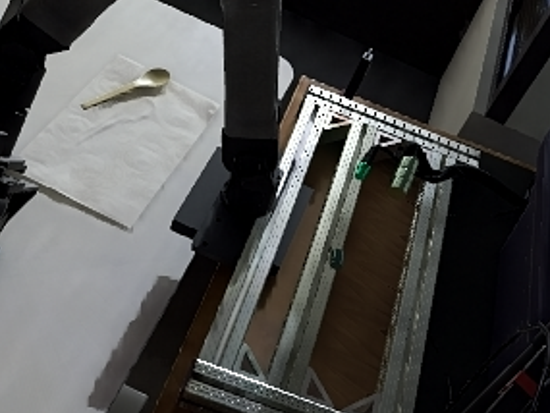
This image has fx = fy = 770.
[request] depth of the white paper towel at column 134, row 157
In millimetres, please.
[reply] Approximately 1087 millimeters
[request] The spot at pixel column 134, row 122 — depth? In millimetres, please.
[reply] Approximately 1128 millimeters
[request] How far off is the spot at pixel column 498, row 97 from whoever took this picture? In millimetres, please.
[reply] Approximately 1194 millimeters
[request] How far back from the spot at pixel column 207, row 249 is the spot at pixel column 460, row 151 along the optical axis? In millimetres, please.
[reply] Approximately 208 millimeters
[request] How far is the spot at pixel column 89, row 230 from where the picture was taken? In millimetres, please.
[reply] Approximately 997 millimeters
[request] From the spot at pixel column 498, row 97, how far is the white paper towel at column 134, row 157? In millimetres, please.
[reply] Approximately 574 millimeters
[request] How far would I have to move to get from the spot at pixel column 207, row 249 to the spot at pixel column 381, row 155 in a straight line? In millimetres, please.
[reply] Approximately 326 millimeters
